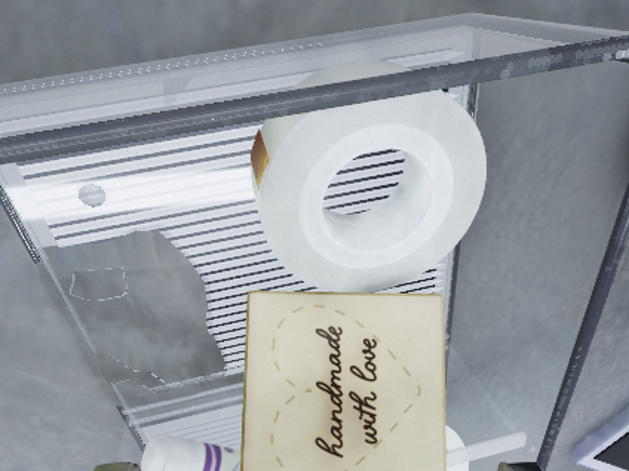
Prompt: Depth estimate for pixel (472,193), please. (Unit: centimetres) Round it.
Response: About 12 centimetres.

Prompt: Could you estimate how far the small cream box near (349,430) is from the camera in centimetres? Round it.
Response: About 12 centimetres.

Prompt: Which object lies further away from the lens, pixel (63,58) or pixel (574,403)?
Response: Pixel (574,403).

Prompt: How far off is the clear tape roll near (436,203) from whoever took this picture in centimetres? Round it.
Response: About 12 centimetres.

